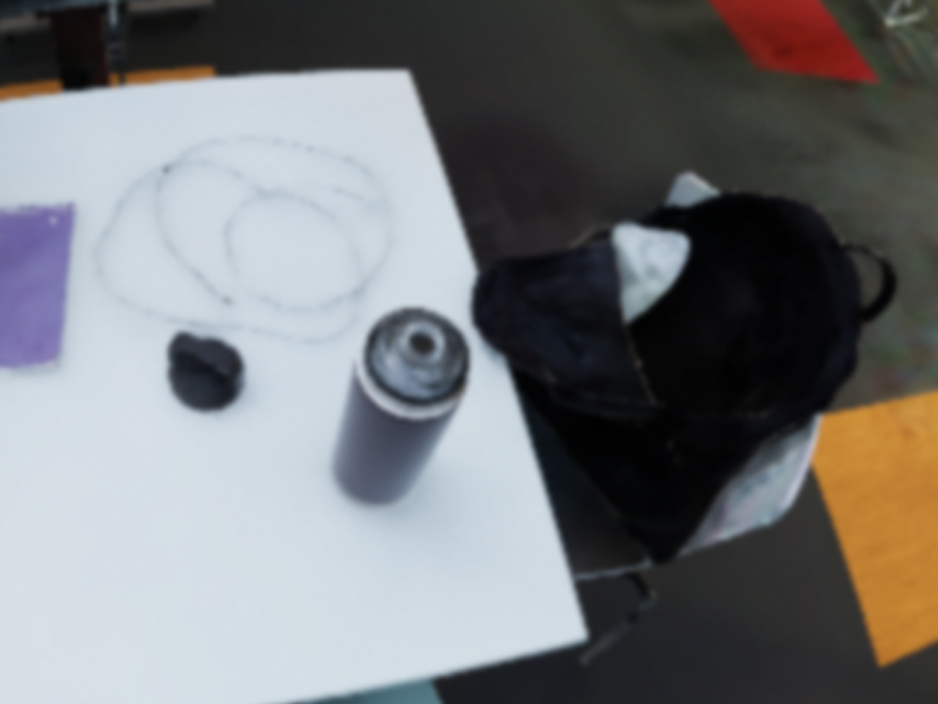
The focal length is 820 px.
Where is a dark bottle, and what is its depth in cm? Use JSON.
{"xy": [369, 443], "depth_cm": 63.3}
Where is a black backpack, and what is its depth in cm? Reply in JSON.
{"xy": [764, 271], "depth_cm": 89.6}
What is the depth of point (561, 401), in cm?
82.5
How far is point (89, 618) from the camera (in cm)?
66.3
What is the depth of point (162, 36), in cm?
205.9
